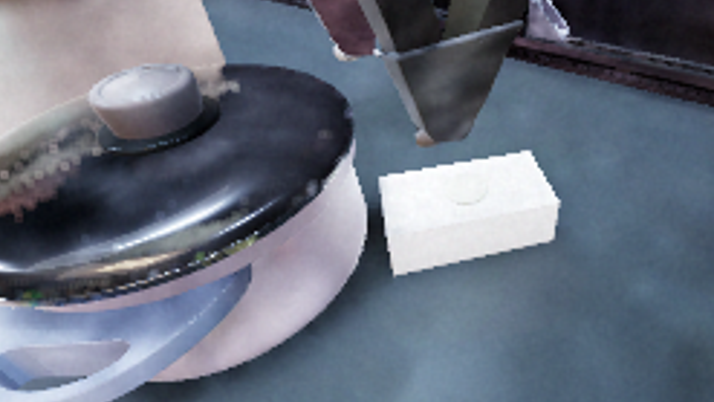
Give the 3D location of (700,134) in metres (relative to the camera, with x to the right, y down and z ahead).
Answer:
(0.201, -0.037, 0.201)

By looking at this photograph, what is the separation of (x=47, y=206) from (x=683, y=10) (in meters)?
0.312

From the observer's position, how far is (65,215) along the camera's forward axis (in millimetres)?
134

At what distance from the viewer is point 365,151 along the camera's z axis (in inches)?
9.67

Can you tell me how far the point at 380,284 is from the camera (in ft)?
0.598

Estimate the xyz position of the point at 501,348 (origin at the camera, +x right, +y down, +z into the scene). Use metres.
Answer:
(0.054, 0.051, 0.152)

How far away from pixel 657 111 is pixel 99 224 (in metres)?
0.268

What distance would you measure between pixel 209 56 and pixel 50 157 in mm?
133

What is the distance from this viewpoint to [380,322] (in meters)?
0.171

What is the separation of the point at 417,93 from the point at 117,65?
19.9cm

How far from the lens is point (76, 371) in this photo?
14.2cm

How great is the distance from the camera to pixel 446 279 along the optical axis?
177 millimetres

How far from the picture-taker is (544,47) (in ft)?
0.892

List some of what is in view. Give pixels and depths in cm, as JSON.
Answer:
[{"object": "cookware", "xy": [134, 186], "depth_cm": 13.7}, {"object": "small block", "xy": [452, 201], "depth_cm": 17.2}]

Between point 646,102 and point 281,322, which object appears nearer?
point 281,322

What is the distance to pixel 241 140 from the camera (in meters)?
0.145
